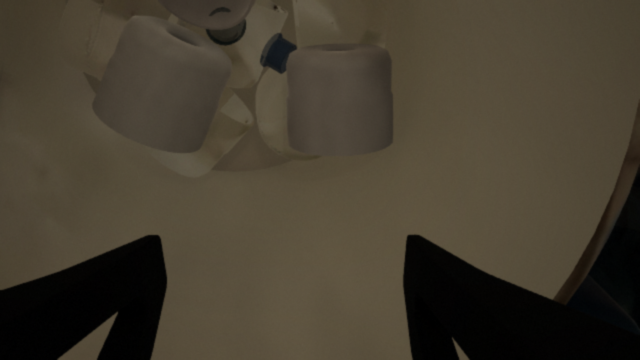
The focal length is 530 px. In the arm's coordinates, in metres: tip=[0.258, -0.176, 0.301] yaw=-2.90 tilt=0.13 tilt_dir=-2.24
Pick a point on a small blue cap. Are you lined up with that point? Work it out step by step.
Small blue cap: pixel (277, 46)
Where the gripper would land: (270, 62)
Error right in the image ≈ 0.004 m
Error up in the image ≈ 0.019 m
Image right, in the arm's axes = (cos(yaw), sin(yaw)) = (cos(-2.90), sin(-2.90)) = (-0.971, -0.239)
Image up, in the arm's axes = (-sin(yaw), cos(yaw)) = (0.239, -0.971)
Move = error right × image right + error up × image up = 0.004 × (-0.971, -0.239) + 0.019 × (0.239, -0.971) = (0.001, -0.019) m
Goal = tip + move = (0.258, -0.176) + (0.001, -0.019) = (0.259, -0.195) m
Distance to move = √(0.001² + (-0.019)²) = 0.019 m
Lined up (within 0.02 m)? 0.019 < 0.02, so yes
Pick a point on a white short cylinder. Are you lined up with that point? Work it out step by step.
White short cylinder: pixel (153, 80)
Where the gripper would land: (270, 62)
Error right in the image ≈ -0.057 m
Error up in the image ≈ 0.012 m (measured parallel to the ground, though from here the point appears below the landing spot)
Image right, in the arm's axes = (cos(yaw), sin(yaw)) = (cos(-2.90), sin(-2.90)) = (-0.971, -0.239)
Image up, in the arm's axes = (-sin(yaw), cos(yaw)) = (0.239, -0.971)
Move = error right × image right + error up × image up = -0.057 × (-0.971, -0.239) + 0.012 × (0.239, -0.971) = (0.058, 0.002) m
Goal = tip + move = (0.258, -0.176) + (0.058, 0.002) = (0.316, -0.174) m
Distance to move = √(0.058² + 0.002²) = 0.058 m
Lined up (within 0.02 m)? 0.058 ≥ 0.02, so no
